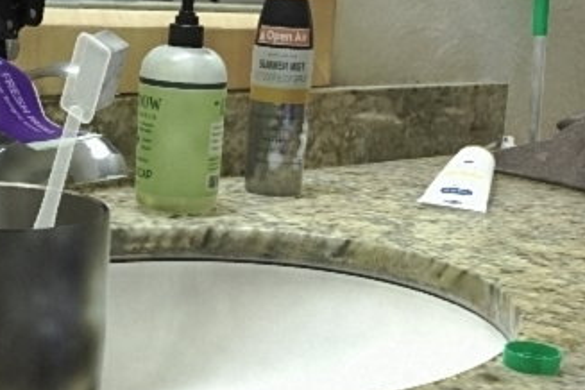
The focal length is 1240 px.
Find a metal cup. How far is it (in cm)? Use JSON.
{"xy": [0, 389], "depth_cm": 41.4}
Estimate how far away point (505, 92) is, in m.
1.424
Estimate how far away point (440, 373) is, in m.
0.877
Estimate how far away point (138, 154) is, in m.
0.970
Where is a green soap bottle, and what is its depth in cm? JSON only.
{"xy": [181, 185], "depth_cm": 95.6}
